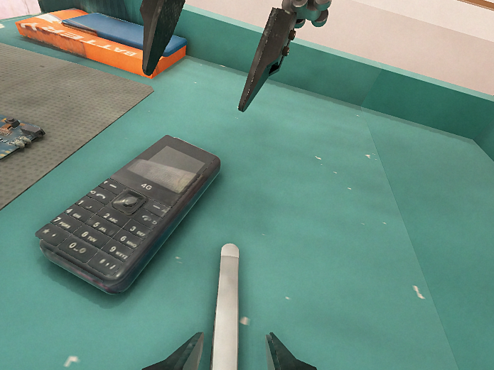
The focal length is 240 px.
- Which gripper-frame move puts the fingers right at the black keypad phone located at (139,190)?
- You'd move 68 mm left, 69 mm up and 51 mm forward.
- Which horizontal and vertical shift centers the end effector on the orange packet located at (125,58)?
- Translate 154 mm left and 251 mm up.
- move needed by the fingertips to reach the blue rectangular slab located at (95,24), gripper frame
- 215 mm left, 321 mm up and 210 mm forward to get there.
- Could you tell me how far to the left or right the spot at (40,68) is from the fingers?
- About 234 mm left.
- How far ahead, along the approach direction, is the orange packet from the gripper fingers?
- Around 184 mm to go.
- Which way, up or down in the wrist camera picture, should the jaws move so they point straight at the spot at (40,68)?
- Nudge it up.
- Depth reading at the spot at (40,68)?
- Approximately 277 mm.
